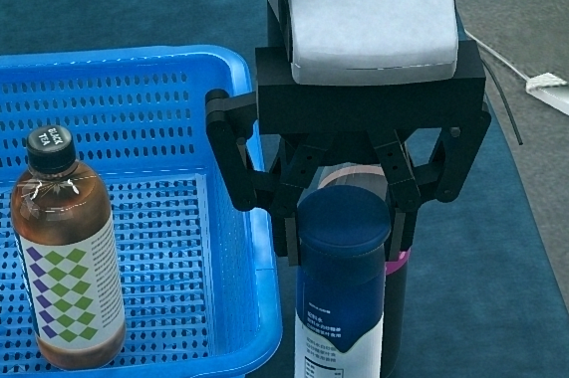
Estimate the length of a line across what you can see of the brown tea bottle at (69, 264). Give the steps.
True span: about 6.4 cm
Endpoints: (22, 271), (117, 257)
Span in pixels = sqrt((117 - 22)^2 + (271 - 257)^2) = 96 px
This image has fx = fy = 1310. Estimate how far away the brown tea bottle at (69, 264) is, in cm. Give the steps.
Distance = focal length * true span / span in pixels = 1310 * 6.4 / 96 = 87.3 cm
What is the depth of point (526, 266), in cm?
103.0
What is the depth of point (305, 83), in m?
0.504
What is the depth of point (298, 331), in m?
0.715
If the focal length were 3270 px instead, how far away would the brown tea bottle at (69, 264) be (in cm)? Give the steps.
Distance = focal length * true span / span in pixels = 3270 * 6.4 / 96 = 218.0 cm
